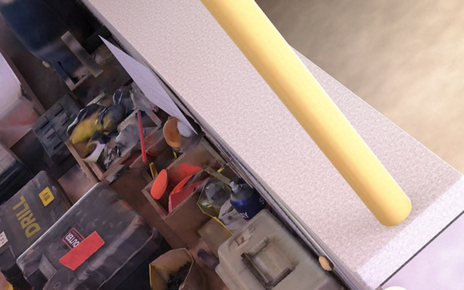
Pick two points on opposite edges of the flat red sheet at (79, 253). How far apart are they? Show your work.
True size: about 10.9 cm
Edge pixels: (65, 265), (100, 237)
Size in pixels = sqrt((100 - 65)^2 + (265 - 237)^2) = 45 px
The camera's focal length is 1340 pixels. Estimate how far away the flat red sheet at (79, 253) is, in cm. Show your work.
Distance from the camera = focal length * true size / size in pixels = 1340 * 10.9 / 45 = 324.6 cm
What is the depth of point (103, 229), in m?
3.218
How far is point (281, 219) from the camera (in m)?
3.018
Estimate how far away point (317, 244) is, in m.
2.335
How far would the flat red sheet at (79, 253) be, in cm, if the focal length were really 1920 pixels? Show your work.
Distance from the camera = focal length * true size / size in pixels = 1920 * 10.9 / 45 = 465.1 cm
